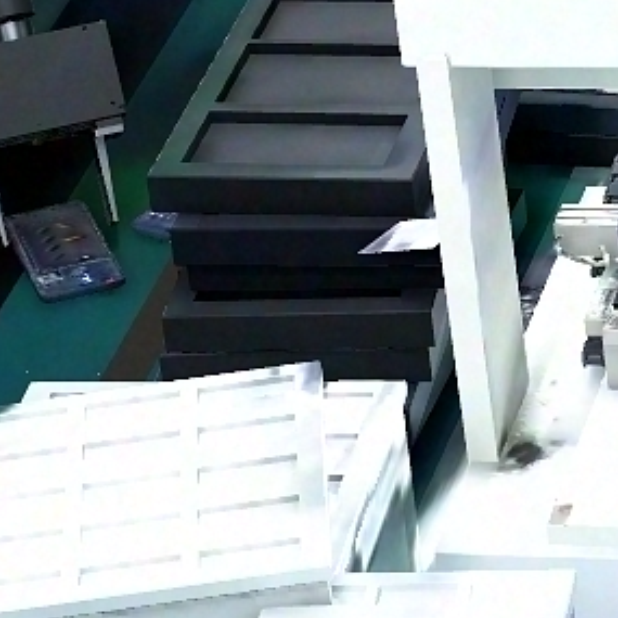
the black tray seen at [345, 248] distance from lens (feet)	13.8
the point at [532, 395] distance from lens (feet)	13.9
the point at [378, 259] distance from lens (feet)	13.8
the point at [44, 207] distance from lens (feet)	15.5
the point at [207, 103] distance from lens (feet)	14.2
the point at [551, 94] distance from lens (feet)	15.3
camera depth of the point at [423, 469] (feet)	13.9
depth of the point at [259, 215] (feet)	13.8
